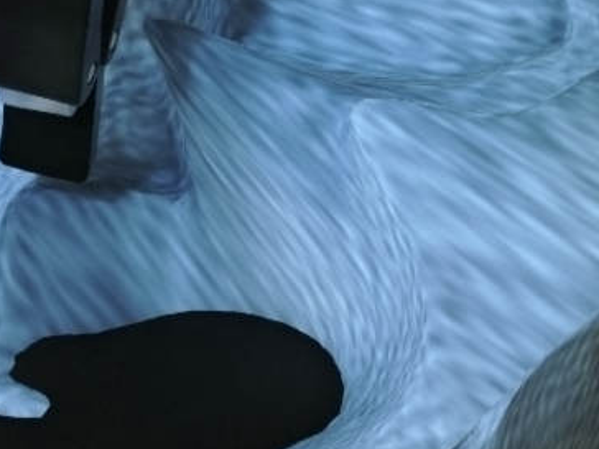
Question: The spot at pixel (x=265, y=370) and the spot at pixel (x=30, y=418): distance? Report lengths in inches.
Answer: 2.1 in

Question: So how far away from us is the spot at pixel (x=580, y=134) in this picture? Report lengths in inches.
Answer: 31.6 in

Question: Estimate depth: the spot at pixel (x=553, y=142). Report lengths in inches.
Answer: 31.5 in

Question: Less than 66 in between the lens and the spot at pixel (x=273, y=115)?
Answer: yes

Question: Report the depth value at the spot at pixel (x=173, y=283). Report lengths in inches.
Answer: 31.8 in

Question: How far does the camera sit from the spot at pixel (x=265, y=370)? Report lengths in inches.
Answer: 31.5 in

